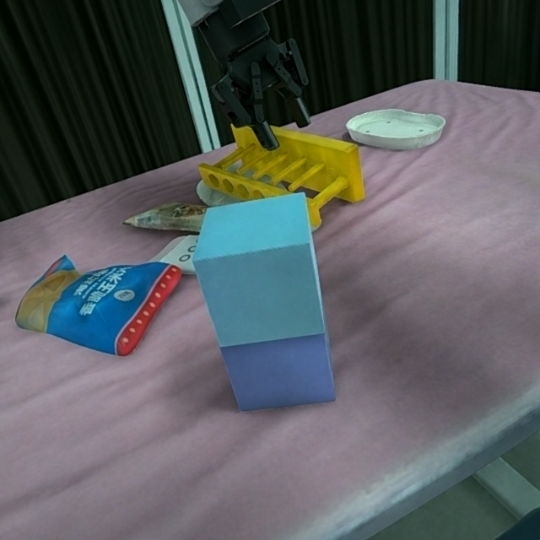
What's the depth of the yellow plastic rack at (306, 155) in this frame?
A: 62 cm
B: 26 cm
C: 17 cm
D: 40 cm
A

Is it the case that the white plastic tray at (375, 125) is closer to the camera than the blue snack bag at (133, 299)?
A: Yes
B: No
B

Tell me the distance between the camera and the brown snack bag at (175, 220).
A: 61 cm
B: 88 cm
C: 125 cm
A

depth from camera for the light blue cube at (235, 248)
A: 13 cm
B: 29 cm
C: 63 cm
D: 137 cm
B

Compute the depth of pixel (325, 264) in camera coordinates.
A: 34 cm
B: 51 cm
B

Estimate depth: pixel (56, 103).
A: 103 cm
B: 340 cm
C: 187 cm
D: 56 cm
A

In the actual world, pixel (56, 103) is how far from the light blue cube at (235, 248)?
A: 37 cm
B: 23 cm
C: 58 cm
D: 91 cm
D

